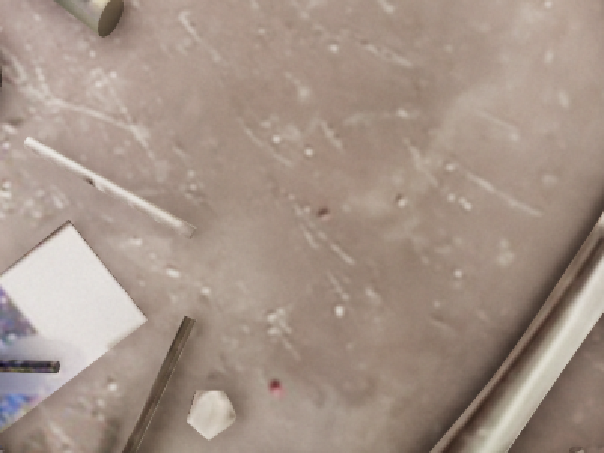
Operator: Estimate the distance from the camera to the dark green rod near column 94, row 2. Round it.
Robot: ~0.10 metres
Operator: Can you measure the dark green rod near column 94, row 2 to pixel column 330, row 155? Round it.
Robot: ~0.05 metres
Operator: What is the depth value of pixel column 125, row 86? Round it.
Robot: ~0.11 metres
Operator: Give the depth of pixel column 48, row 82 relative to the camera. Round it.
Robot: ~0.11 metres
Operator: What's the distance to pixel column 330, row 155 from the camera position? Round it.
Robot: ~0.11 metres
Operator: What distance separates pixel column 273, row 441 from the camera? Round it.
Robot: ~0.11 metres
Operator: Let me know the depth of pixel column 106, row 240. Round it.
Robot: ~0.11 metres
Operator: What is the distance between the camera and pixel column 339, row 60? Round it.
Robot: ~0.11 metres
